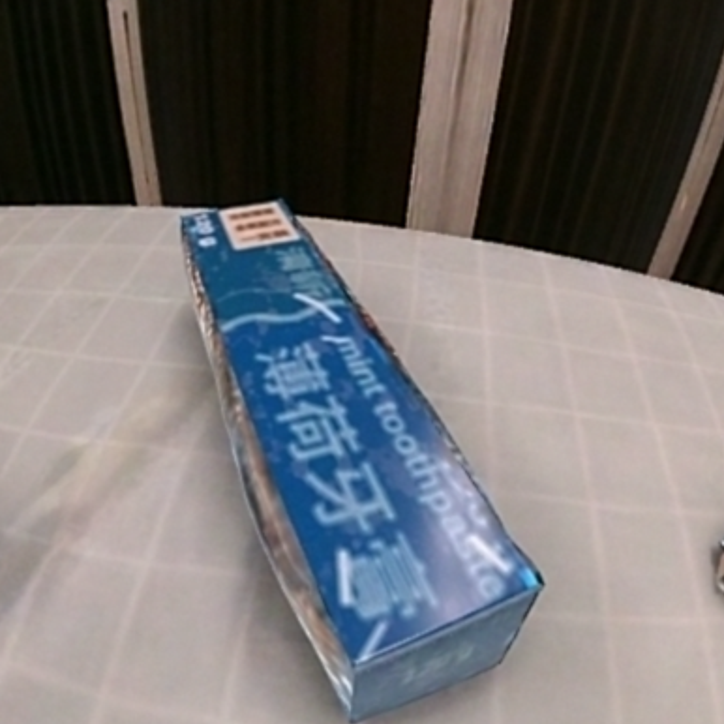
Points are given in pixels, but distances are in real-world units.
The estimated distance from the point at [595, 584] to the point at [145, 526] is 16 cm.
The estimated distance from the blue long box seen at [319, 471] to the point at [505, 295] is 19 cm.
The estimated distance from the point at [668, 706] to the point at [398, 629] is 10 cm.
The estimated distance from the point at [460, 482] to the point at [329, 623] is 5 cm.
